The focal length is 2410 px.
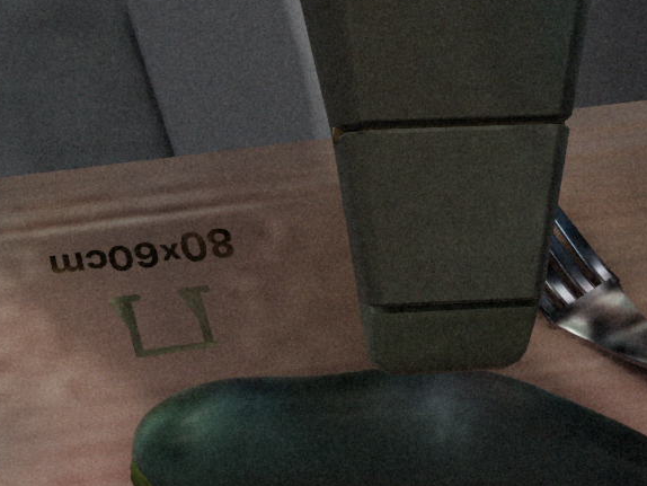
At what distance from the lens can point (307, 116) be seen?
3.511 ft

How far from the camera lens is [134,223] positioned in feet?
2.446

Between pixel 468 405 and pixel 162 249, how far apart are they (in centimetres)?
13.0

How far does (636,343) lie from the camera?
71.0cm

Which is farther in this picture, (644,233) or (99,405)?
(644,233)

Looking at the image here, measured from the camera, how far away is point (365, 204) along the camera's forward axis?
0.390 metres

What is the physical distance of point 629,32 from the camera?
3.461 ft

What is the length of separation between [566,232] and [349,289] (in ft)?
0.225

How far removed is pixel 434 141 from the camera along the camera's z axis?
388mm

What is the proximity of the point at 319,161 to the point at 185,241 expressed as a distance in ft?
0.185

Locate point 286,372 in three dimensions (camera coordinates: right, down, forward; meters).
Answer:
(-0.011, 0.038, 0.704)

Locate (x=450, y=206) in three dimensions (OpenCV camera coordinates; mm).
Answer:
(21, -6, 391)

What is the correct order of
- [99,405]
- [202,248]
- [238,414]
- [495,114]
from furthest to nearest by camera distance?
[202,248], [99,405], [238,414], [495,114]

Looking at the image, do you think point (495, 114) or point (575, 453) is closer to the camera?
point (495, 114)

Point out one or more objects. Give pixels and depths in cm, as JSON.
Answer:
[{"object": "green vegetable", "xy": [449, 447], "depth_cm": 65.0}]

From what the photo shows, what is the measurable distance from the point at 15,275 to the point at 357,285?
340 millimetres

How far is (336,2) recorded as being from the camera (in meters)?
0.383

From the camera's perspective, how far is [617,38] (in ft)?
3.469
